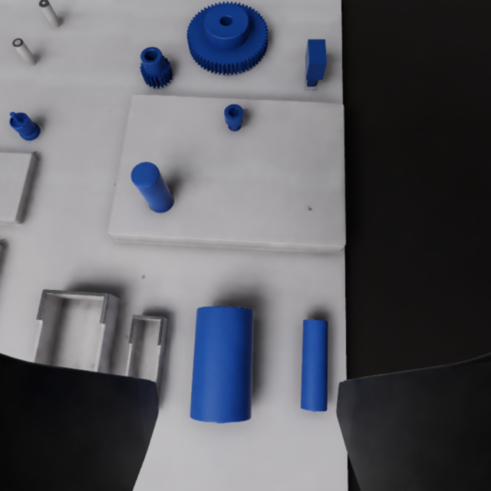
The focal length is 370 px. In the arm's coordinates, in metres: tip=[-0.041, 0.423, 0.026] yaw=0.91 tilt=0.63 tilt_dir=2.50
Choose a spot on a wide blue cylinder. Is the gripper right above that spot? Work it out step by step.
Wide blue cylinder: pixel (226, 360)
Going straight down, the gripper lands at: (250, 376)
Error right in the picture ≈ -0.013 m
Error up in the picture ≈ 0.008 m
Picture right, in the arm's axes = (cos(yaw), sin(yaw)) = (cos(0.91), sin(0.91)) = (0.614, 0.790)
Picture up, in the arm's axes = (-sin(yaw), cos(yaw)) = (-0.790, 0.614)
Move = error right × picture right + error up × picture up = -0.013 × (0.614, 0.790) + 0.008 × (-0.790, 0.614) = (-0.014, -0.005) m
Target = tip + move = (-0.041, 0.423) + (-0.014, -0.005) = (-0.055, 0.418) m
Length of the move = √((-0.014)² + (-0.005)²) = 0.015 m
Lined up (within 0.02 m)? 0.015 < 0.02, so yes
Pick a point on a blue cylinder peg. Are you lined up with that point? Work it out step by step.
Blue cylinder peg: pixel (161, 199)
Going straight down, the gripper lands at: (250, 376)
Error right in the picture ≈ -0.054 m
Error up in the picture ≈ 0.101 m
Picture right, in the arm's axes = (cos(yaw), sin(yaw)) = (cos(0.91), sin(0.91)) = (0.614, 0.790)
Picture up, in the arm's axes = (-sin(yaw), cos(yaw)) = (-0.790, 0.614)
Move = error right × picture right + error up × picture up = -0.054 × (0.614, 0.790) + 0.101 × (-0.790, 0.614) = (-0.113, 0.019) m
Target = tip + move = (-0.041, 0.423) + (-0.113, 0.019) = (-0.154, 0.442) m
Length of the move = √((-0.113)² + 0.019²) = 0.115 m
Lined up (within 0.02 m)? 0.115 ≥ 0.02, so no
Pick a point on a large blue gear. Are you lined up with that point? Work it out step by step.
Large blue gear: pixel (218, 35)
Going straight down, the gripper lands at: (250, 376)
Error right in the picture ≈ -0.023 m
Error up in the picture ≈ 0.234 m
Picture right, in the arm's axes = (cos(yaw), sin(yaw)) = (cos(0.91), sin(0.91)) = (0.614, 0.790)
Picture up, in the arm's axes = (-sin(yaw), cos(yaw)) = (-0.790, 0.614)
Move = error right × picture right + error up × picture up = -0.023 × (0.614, 0.790) + 0.234 × (-0.790, 0.614) = (-0.199, 0.126) m
Target = tip + move = (-0.041, 0.423) + (-0.199, 0.126) = (-0.240, 0.549) m
Length of the move = √((-0.199)² + 0.126²) = 0.236 m
Lined up (within 0.02 m)? 0.236 ≥ 0.02, so no
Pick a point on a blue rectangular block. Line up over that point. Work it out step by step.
Blue rectangular block: pixel (313, 57)
Going straight down, the gripper lands at: (250, 376)
Error right in the picture ≈ 0.043 m
Error up in the picture ≈ 0.208 m
Picture right, in the arm's axes = (cos(yaw), sin(yaw)) = (cos(0.91), sin(0.91)) = (0.614, 0.790)
Picture up, in the arm's axes = (-sin(yaw), cos(yaw)) = (-0.790, 0.614)
Move = error right × picture right + error up × picture up = 0.043 × (0.614, 0.790) + 0.208 × (-0.790, 0.614) = (-0.138, 0.162) m
Target = tip + move = (-0.041, 0.423) + (-0.138, 0.162) = (-0.179, 0.585) m
Length of the move = √((-0.138)² + 0.162²) = 0.213 m
Lined up already (within 0.02 m)? 0.213 ≥ 0.02, so no
